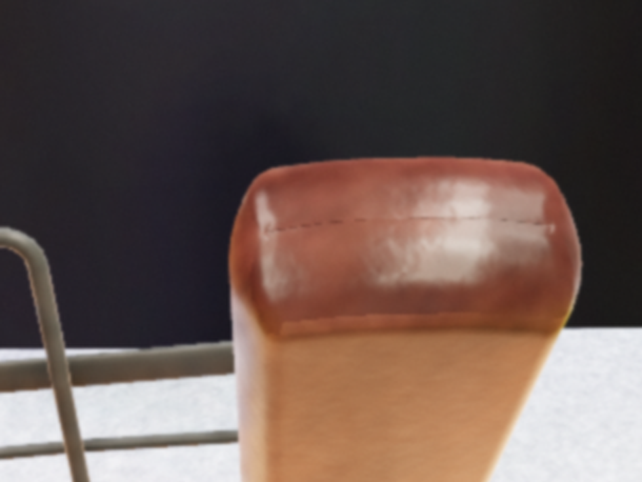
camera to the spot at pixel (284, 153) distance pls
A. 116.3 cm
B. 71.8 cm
A
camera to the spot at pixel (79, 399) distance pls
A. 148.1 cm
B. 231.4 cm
A
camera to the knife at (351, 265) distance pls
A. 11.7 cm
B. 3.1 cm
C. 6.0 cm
C
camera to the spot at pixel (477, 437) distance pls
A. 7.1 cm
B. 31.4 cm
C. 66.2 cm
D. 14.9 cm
A
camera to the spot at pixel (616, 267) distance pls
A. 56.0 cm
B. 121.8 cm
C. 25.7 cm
B
